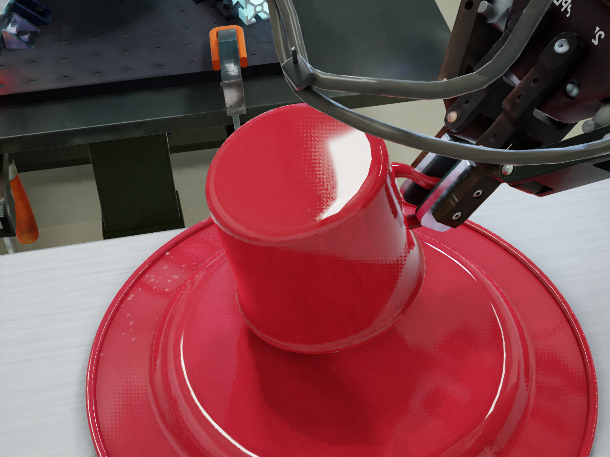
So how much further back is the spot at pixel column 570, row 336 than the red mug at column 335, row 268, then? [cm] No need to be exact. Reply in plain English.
From the camera, the spot at pixel column 570, row 336 is more distant than the red mug at column 335, row 268 by 10cm.
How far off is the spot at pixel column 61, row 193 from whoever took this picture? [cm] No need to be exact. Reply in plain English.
Measured from the camera, the spot at pixel column 61, row 193 is 198cm away.
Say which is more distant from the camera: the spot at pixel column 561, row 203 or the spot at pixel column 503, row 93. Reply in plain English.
Comparing the spot at pixel column 503, row 93 and the spot at pixel column 561, row 203, the more distant object is the spot at pixel column 561, row 203.
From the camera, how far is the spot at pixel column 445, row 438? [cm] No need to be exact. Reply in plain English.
The picture puts the spot at pixel column 445, row 438 at a depth of 47cm.
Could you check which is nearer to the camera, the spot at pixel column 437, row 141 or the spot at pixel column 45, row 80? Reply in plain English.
Of the two, the spot at pixel column 437, row 141 and the spot at pixel column 45, row 80, the one nearest the camera is the spot at pixel column 437, row 141.
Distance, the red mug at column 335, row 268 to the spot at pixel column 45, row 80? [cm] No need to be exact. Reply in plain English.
distance from the red mug at column 335, row 268 to the spot at pixel column 45, row 80 is roughly 47cm
